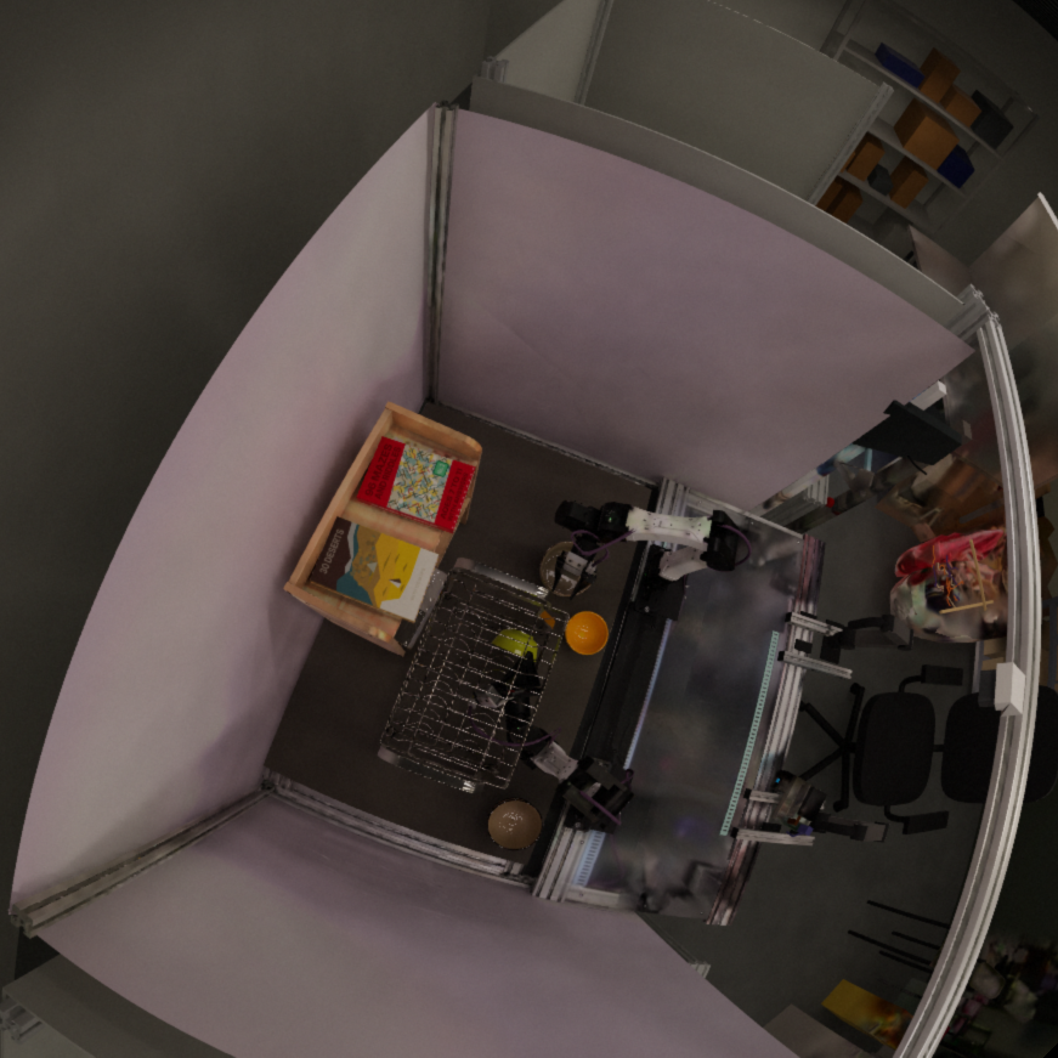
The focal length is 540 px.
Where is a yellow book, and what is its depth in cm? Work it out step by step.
Location: (358, 578)
Opposite edges: (321, 549), (426, 589)
Size in pixels = sqrt((426 - 321)^2 + (589 - 549)^2) = 112 px
Real size: about 20.0 cm
Depth = focal length * real size / size in pixels = 540 * 20.0 / 112 = 96.4 cm
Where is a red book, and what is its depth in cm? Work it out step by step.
Location: (420, 492)
Opposite edges: (369, 467), (463, 500)
Size in pixels = sqrt((463 - 369)^2 + (500 - 467)^2) = 100 px
Real size: about 18.8 cm
Depth = focal length * real size / size in pixels = 540 * 18.8 / 100 = 101.5 cm
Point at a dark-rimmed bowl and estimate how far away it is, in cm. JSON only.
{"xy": [525, 820], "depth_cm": 112.9}
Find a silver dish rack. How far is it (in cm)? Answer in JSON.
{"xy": [430, 771], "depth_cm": 83.3}
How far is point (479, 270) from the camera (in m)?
1.092
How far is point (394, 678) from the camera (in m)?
1.269
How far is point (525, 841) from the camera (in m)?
1.087
